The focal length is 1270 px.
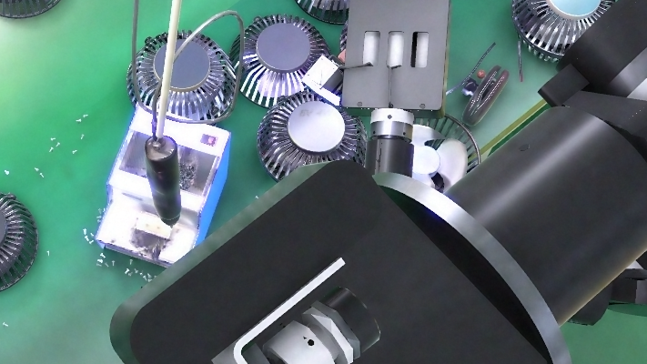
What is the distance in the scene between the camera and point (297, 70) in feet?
5.658

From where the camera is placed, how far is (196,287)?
25.03 inches

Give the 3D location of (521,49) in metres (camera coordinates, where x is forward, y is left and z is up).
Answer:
(1.826, -0.278, 0.186)

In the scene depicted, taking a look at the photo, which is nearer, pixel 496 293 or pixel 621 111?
pixel 496 293

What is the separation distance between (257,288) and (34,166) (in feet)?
3.556

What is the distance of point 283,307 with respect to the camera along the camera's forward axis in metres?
0.651

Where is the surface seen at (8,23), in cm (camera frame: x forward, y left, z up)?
(175.5, 44.0, 22.3)

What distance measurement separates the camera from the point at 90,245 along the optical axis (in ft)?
5.364

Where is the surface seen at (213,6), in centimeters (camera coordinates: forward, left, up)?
(180.1, 15.6, 24.8)

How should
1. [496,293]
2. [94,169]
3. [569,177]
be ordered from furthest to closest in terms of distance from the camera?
1. [94,169]
2. [569,177]
3. [496,293]

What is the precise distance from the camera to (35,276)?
160.9 centimetres

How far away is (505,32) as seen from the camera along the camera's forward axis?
183.4 centimetres

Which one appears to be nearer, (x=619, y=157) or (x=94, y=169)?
(x=619, y=157)

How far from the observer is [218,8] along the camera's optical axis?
1800 mm

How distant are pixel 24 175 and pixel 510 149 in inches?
34.56

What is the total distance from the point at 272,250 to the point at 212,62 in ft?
3.382

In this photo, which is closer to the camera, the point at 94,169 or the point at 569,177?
the point at 569,177

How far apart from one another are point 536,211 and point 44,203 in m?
0.895

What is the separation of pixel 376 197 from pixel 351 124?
96.9 centimetres

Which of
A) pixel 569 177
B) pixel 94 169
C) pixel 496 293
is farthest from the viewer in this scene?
pixel 94 169

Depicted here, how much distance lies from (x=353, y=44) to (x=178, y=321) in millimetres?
779

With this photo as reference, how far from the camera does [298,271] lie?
65.8 centimetres

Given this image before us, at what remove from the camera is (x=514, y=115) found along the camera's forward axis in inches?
70.13
